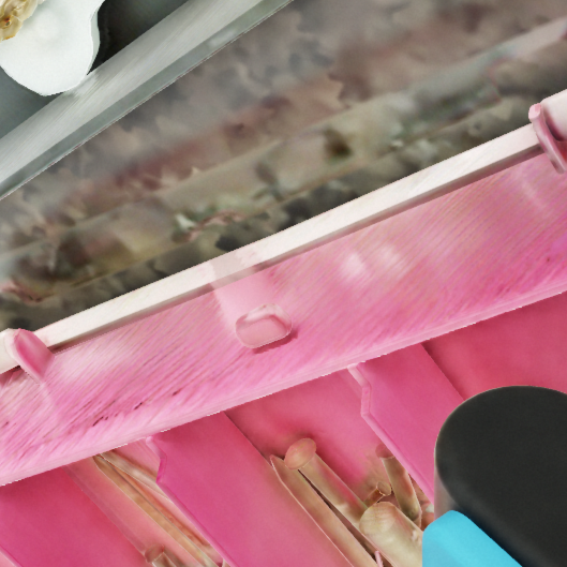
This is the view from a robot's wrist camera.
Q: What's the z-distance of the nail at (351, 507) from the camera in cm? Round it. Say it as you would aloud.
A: nineteen centimetres
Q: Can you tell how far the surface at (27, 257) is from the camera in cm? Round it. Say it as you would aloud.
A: twenty-one centimetres
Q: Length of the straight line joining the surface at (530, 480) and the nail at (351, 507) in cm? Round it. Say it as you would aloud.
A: nine centimetres
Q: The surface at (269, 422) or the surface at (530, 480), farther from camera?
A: the surface at (269, 422)
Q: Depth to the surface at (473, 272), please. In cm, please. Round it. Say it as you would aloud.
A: fifteen centimetres
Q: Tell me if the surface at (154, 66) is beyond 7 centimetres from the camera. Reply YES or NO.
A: YES
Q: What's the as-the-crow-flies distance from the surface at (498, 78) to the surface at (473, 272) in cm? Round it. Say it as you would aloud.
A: four centimetres
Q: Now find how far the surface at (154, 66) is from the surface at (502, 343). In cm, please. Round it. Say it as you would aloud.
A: six centimetres
